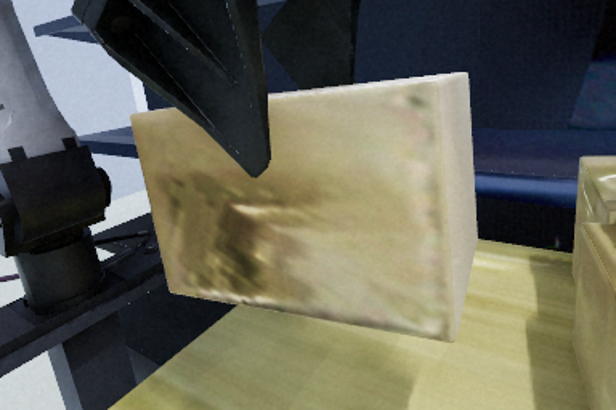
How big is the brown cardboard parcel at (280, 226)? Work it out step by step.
Actual span ≈ 14.8 cm
Opposite edges: (157, 241), (476, 204)
Span in the image = √((476 - 157)² + (241 - 204)²) = 321 px
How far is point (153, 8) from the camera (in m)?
0.130
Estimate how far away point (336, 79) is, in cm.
21.4
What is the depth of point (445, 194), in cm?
12.1
